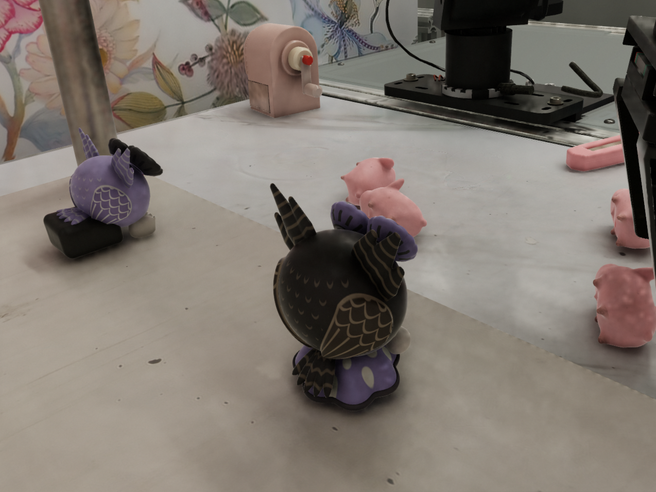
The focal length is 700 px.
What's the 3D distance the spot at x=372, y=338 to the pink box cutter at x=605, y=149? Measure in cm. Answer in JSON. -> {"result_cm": 41.7}
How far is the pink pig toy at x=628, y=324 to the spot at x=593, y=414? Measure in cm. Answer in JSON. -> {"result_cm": 14.0}
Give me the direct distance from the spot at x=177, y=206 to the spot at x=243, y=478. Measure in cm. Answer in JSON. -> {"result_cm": 19.0}
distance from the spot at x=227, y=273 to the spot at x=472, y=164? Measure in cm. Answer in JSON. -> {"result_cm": 33.3}
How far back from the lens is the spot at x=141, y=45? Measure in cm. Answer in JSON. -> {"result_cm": 77.6}
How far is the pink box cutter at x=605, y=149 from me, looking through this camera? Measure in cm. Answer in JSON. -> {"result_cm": 52.9}
